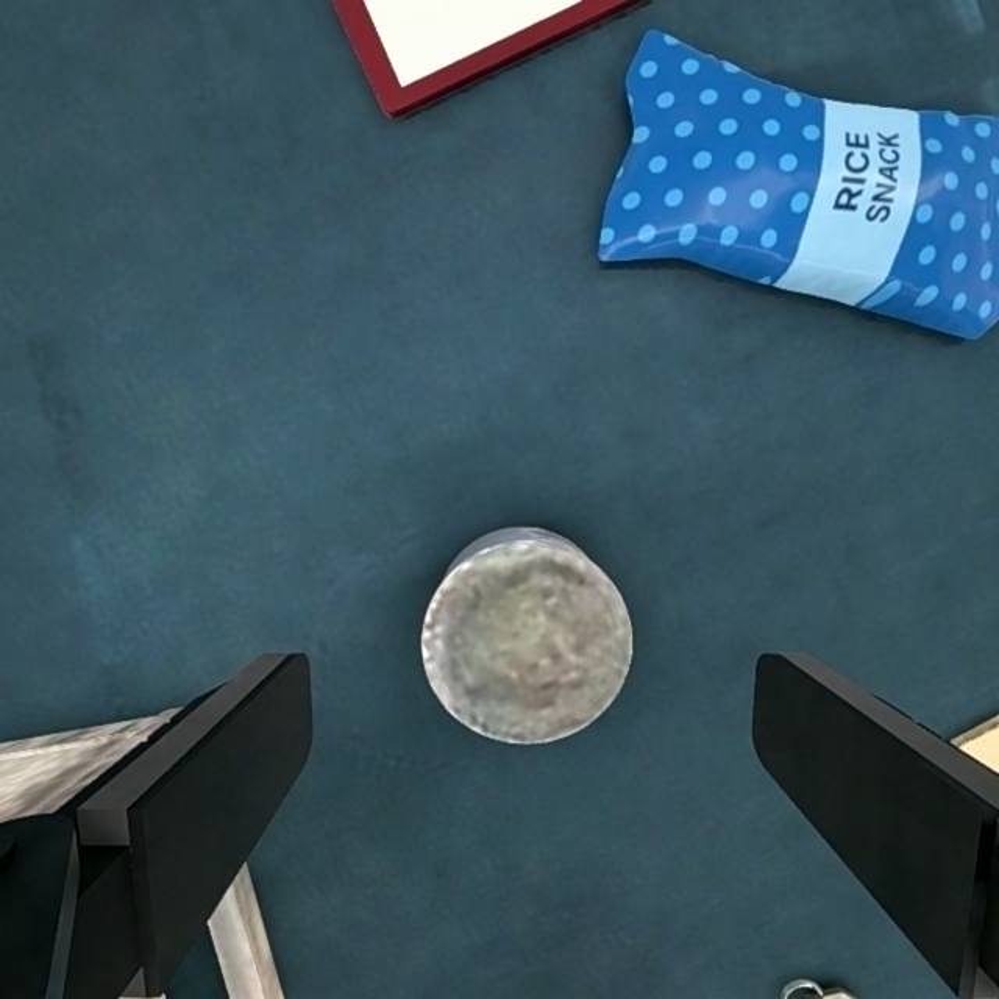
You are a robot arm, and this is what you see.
Measured sideways from the fingers, the position of the blue snack packet at column 865, row 209 is 9.3 centimeters to the right.
Centering the tool tip on the spot at pixel column 292, row 885 calls for a sideways translation of 8.3 centimeters to the left.
My fingers reach the spot at pixel column 163, row 501 once I move 11.8 centimeters to the left, 3.1 centimeters up and 5.7 centimeters forward.
Pointing the fingers straight at the spot at pixel column 417, row 715 calls for a shift of 3.5 centimeters to the left and 4.5 centimeters down.
Looking down the gripper's axis, the fingertips are behind the blue snack packet at column 865, row 209 by 4.0 centimeters.
The axial distance from the jaws to the spot at pixel column 292, row 885 is 5.7 centimeters.
